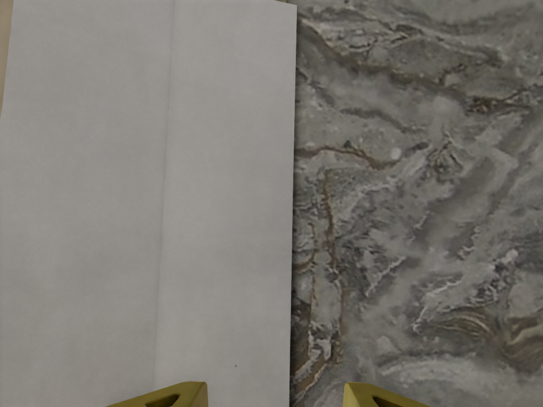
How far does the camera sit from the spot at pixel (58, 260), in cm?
approximately 12.4 cm
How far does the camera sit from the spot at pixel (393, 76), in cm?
approximately 17.0 cm
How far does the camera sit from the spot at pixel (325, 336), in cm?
approximately 15.7 cm
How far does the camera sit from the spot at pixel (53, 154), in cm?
approximately 12.7 cm
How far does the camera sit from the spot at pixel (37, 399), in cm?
approximately 11.7 cm
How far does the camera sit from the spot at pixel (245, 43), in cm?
approximately 16.4 cm
